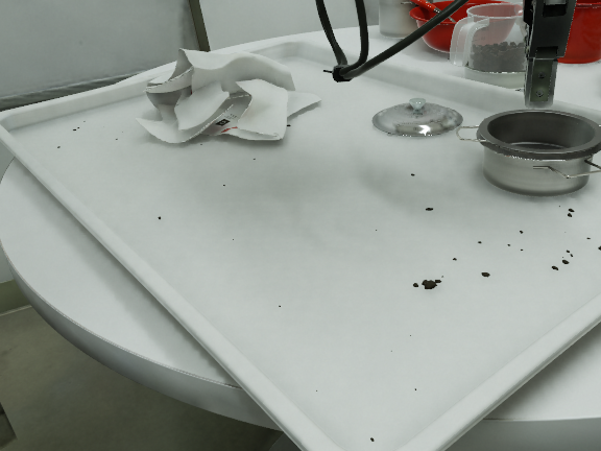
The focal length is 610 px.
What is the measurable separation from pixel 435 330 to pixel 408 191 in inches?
7.11

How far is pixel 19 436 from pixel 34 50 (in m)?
0.840

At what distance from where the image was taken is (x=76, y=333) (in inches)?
16.15

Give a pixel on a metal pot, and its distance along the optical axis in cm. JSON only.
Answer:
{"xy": [568, 127], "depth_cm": 52.9}

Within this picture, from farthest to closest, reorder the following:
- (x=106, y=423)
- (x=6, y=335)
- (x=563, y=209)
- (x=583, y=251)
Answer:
(x=6, y=335) → (x=106, y=423) → (x=563, y=209) → (x=583, y=251)

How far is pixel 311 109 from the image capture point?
714mm

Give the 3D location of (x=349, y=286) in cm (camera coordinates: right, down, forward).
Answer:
(3.2, 4.1, 40.6)

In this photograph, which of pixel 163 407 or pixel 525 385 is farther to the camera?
pixel 163 407

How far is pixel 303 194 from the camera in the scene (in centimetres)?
52.7

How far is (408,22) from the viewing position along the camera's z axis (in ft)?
3.180

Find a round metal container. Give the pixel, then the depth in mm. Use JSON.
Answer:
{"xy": [513, 175], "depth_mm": 489}

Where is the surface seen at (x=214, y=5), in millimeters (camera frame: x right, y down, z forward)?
(-207, -528, 1470)

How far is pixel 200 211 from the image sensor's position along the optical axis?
1.687 ft

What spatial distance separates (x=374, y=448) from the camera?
292 millimetres

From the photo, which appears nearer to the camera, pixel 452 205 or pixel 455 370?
pixel 455 370

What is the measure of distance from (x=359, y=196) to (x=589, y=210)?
0.180 m

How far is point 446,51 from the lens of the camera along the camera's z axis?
0.882 metres

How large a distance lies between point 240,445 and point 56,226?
0.805 m

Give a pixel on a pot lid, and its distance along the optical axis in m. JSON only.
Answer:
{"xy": [391, 121], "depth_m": 0.635}

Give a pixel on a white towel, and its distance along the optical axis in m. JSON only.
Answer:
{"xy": [255, 112], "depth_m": 0.650}

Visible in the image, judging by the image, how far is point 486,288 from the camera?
1.287 feet
